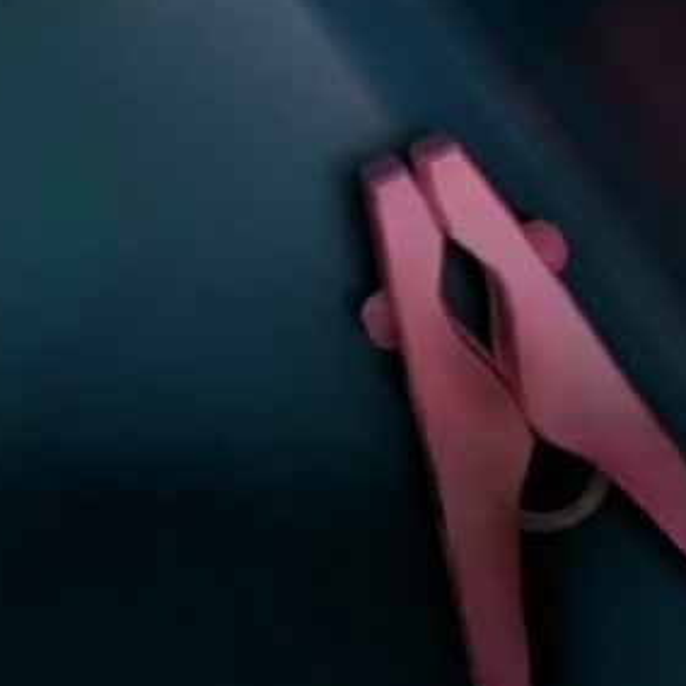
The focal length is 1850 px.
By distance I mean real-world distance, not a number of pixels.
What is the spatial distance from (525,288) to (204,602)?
0.040 m

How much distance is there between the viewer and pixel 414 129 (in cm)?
15.1

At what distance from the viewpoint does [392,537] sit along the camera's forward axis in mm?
157

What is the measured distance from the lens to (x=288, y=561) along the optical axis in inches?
6.19

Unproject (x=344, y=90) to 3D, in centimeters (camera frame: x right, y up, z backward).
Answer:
(0.0, 2.0, -15.0)

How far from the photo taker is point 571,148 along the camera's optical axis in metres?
0.146

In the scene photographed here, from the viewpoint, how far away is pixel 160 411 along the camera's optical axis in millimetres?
154

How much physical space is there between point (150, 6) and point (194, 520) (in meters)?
0.042

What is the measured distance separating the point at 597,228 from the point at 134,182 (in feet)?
0.124

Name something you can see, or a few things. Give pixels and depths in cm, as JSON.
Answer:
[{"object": "pink clothespin", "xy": [539, 336], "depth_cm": 14.2}]

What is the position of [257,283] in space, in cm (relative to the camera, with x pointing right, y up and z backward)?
(-0.7, 0.5, -15.2)

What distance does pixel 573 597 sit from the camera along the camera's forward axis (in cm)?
16.0

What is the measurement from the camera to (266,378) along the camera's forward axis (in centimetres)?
15.4

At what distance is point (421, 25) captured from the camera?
0.484 feet
